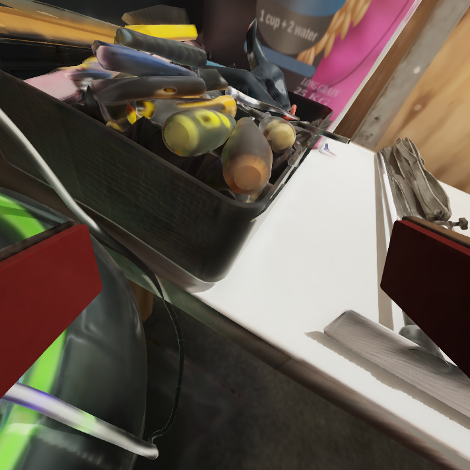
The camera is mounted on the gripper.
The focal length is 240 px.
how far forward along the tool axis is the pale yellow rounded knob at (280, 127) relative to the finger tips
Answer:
15.3 centimeters
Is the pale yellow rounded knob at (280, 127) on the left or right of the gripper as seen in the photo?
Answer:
Right
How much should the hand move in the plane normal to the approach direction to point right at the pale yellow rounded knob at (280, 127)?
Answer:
Right: 3.5 centimeters; up: 4.6 centimeters
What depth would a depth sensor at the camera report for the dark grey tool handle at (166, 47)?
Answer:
25.2 centimeters
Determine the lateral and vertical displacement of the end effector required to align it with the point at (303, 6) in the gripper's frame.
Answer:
Right: 8.8 centimeters; up: 21.2 centimeters
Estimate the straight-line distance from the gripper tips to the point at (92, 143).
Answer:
13.7 centimeters
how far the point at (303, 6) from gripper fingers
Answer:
41.4 centimeters
